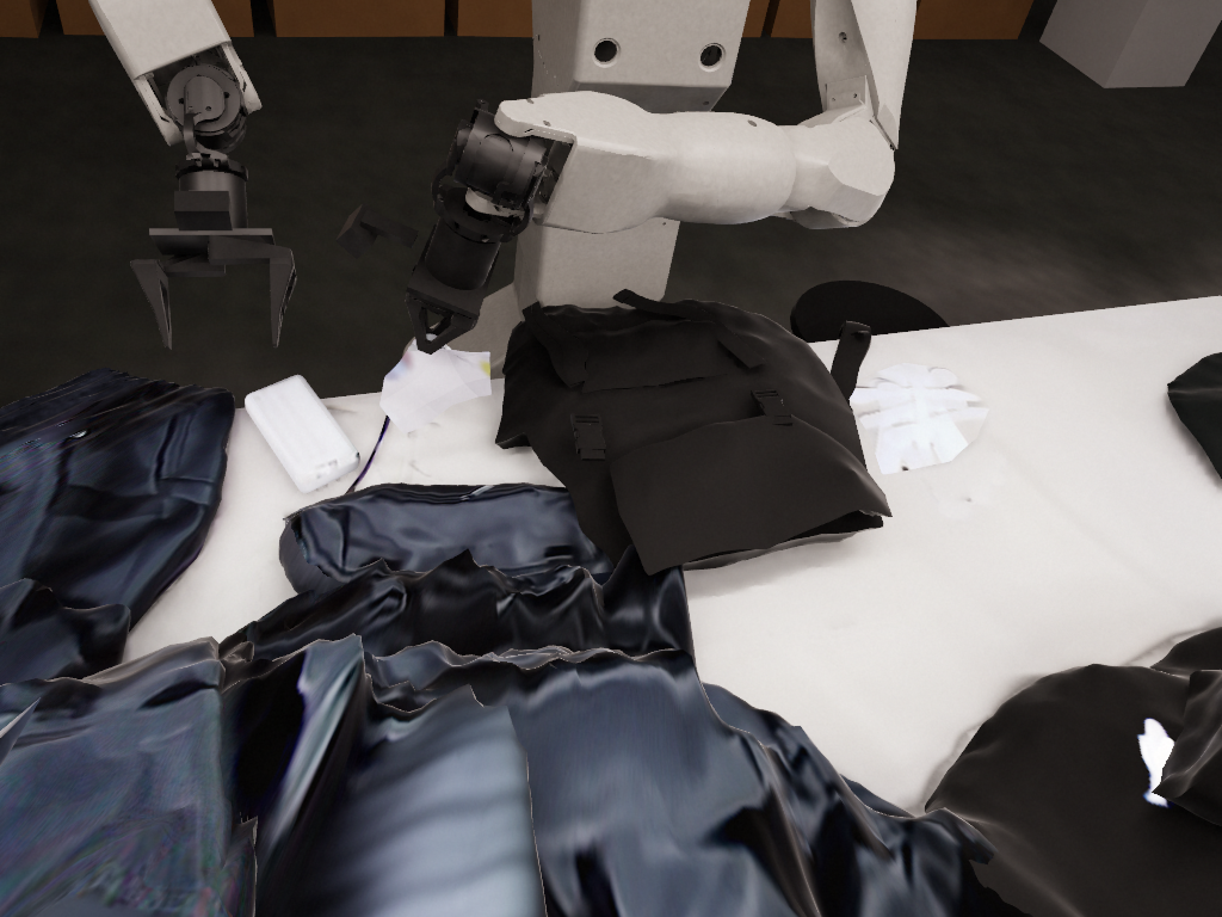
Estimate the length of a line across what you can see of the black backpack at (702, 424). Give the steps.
Physical size ≈ 42.8 cm
Opposite edges: (501, 448), (851, 407)
Size in the image = √((851 - 501)² + (448 - 407)²) = 352 px
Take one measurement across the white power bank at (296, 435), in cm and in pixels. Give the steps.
Physical size ≈ 7.5 cm
Opposite edges: (273, 451), (330, 413)
Size in the image = √((330 - 273)² + (451 - 413)²) = 69 px
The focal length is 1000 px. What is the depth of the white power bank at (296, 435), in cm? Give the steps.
Distance = focal length · physical size / size in the image = 1000 · 7.5 / 69 = 108.7 cm
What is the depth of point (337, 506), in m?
0.98
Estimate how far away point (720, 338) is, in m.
1.21
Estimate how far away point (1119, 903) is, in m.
0.75
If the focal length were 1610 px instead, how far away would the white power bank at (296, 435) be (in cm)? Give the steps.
Distance = focal length · physical size / size in the image = 1610 · 7.5 / 69 = 175.0 cm
